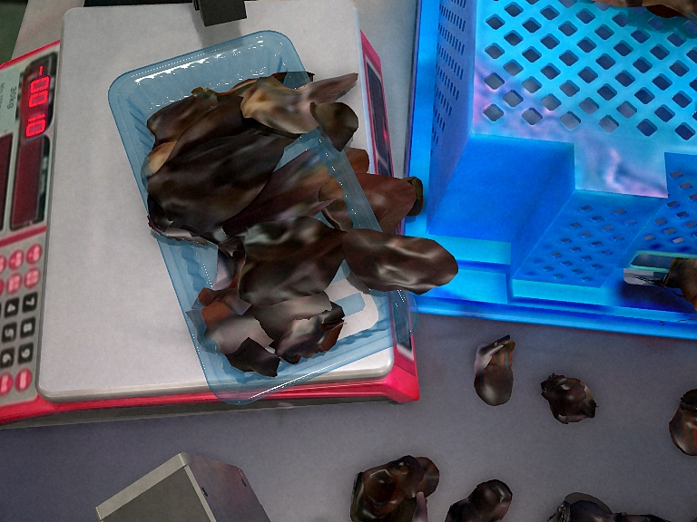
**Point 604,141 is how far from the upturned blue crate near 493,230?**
4.9 inches.

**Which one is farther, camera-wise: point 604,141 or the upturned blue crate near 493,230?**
The upturned blue crate near 493,230.

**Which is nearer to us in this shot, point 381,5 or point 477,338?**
Point 477,338.

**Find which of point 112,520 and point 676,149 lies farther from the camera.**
Point 676,149.

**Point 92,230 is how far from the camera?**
19.6 inches.

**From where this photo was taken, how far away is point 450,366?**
22.8 inches.

